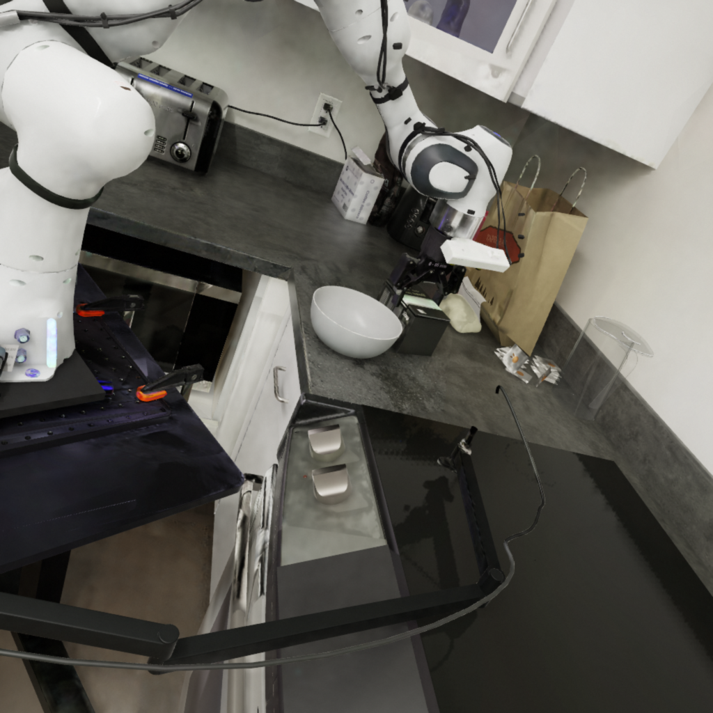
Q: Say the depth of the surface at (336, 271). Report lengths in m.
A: about 1.34 m
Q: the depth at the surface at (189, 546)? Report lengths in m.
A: about 1.62 m
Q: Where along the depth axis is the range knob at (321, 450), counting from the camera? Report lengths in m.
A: about 0.80 m
